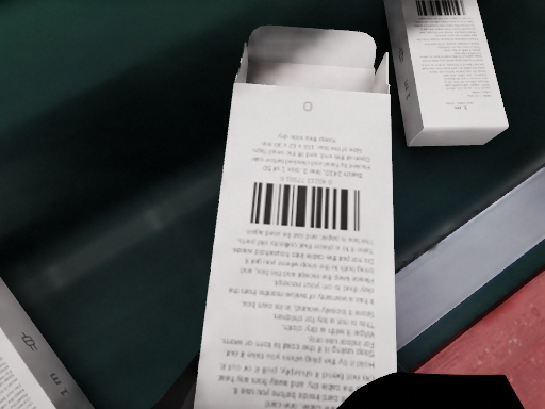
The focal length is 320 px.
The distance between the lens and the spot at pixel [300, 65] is 15.0 cm.
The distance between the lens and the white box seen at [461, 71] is 24.0 cm.
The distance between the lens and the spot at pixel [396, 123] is 26.0 cm.
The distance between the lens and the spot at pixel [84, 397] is 19.9 cm.
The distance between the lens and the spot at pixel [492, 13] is 29.2 cm.
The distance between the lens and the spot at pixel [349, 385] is 9.8 cm.
